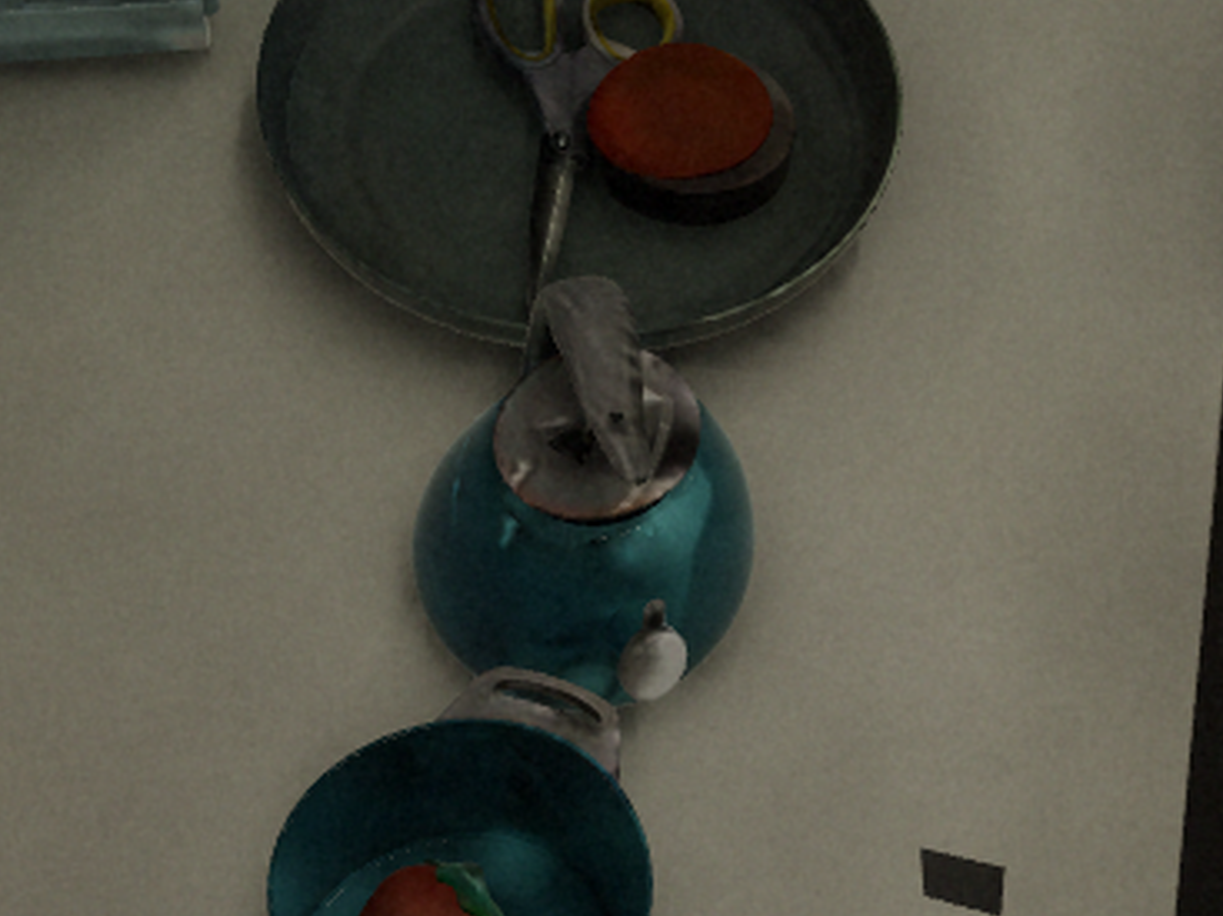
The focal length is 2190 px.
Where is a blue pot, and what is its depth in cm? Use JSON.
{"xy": [431, 787], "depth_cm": 70.5}
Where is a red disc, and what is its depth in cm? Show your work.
Position in the image: (714, 134)
Opposite edges: (590, 134), (796, 134)
Size in pixels = 796 − 590 = 206 px
Actual size ≈ 8.2 cm
Depth = focal length × actual size / size in pixels = 2190 × 8.2 / 206 = 87.2 cm
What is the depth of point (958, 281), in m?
0.870
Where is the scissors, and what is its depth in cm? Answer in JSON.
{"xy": [561, 121], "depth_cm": 87.2}
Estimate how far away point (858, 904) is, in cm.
73.9
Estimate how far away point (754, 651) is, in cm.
78.3
